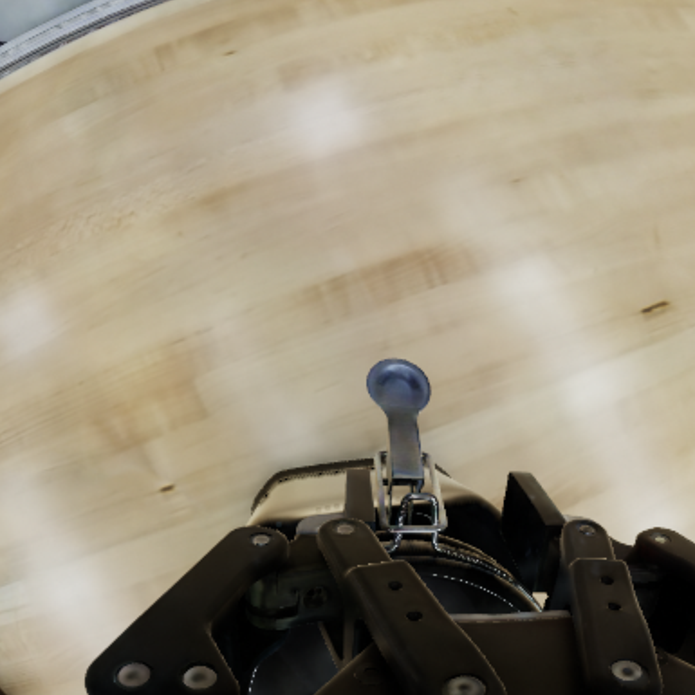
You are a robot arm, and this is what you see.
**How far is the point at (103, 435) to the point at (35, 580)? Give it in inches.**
4.4 in or so.

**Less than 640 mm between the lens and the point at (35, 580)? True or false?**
True

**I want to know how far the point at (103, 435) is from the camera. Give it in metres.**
The camera is 0.314 m from the point at (103, 435).

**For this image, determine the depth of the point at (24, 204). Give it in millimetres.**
The depth is 328 mm.

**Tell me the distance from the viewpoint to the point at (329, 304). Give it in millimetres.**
I'd estimate 328 mm.

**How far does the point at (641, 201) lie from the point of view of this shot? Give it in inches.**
It's roughly 13.6 in from the lens.

